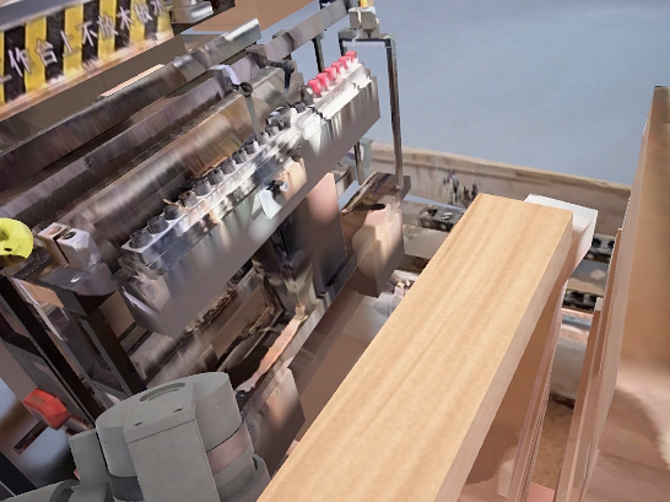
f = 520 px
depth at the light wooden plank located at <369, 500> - 13.7 centimeters
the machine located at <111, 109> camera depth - 79.3 centimeters
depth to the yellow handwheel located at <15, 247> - 55.2 centimeters
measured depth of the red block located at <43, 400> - 80.0 centimeters
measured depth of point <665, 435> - 12.4 centimeters
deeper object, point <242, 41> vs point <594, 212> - Point <242, 41>
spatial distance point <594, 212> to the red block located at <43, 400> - 81.7 centimeters
